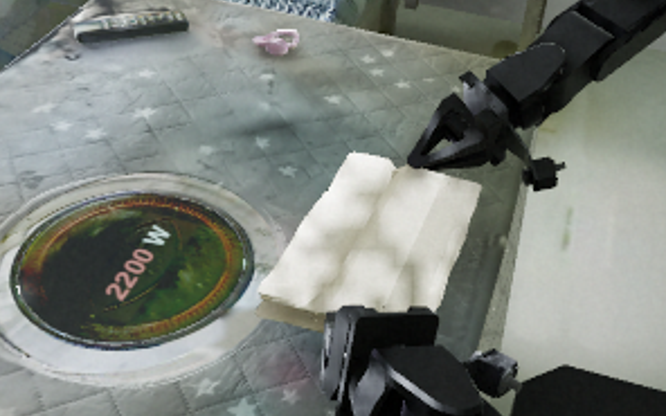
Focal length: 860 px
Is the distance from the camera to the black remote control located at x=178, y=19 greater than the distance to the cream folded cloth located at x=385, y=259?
yes

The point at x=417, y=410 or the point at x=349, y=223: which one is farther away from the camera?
The point at x=349, y=223 is more distant.

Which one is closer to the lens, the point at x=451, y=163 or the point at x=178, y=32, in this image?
Looks like the point at x=451, y=163.

